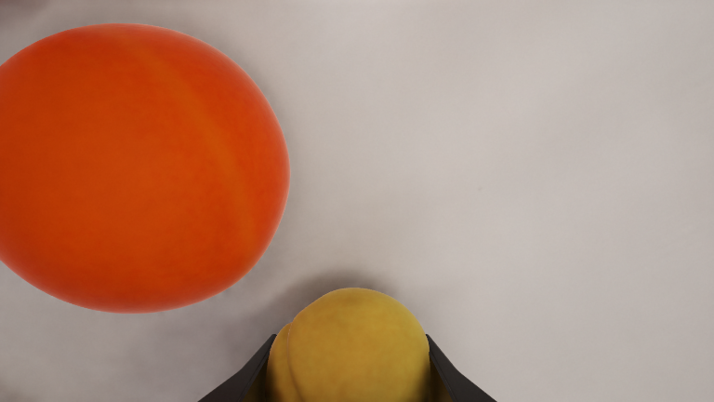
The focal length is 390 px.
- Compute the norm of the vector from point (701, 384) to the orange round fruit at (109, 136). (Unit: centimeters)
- Around 27.6 cm.
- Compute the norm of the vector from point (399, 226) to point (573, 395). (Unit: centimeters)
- Around 13.6 cm.
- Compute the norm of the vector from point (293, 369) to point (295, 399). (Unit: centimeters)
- Around 0.9 cm.
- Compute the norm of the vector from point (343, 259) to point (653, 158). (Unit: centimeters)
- Around 12.7 cm.
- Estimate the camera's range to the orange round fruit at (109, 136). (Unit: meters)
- Around 0.074 m.
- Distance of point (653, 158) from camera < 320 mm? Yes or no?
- Yes.
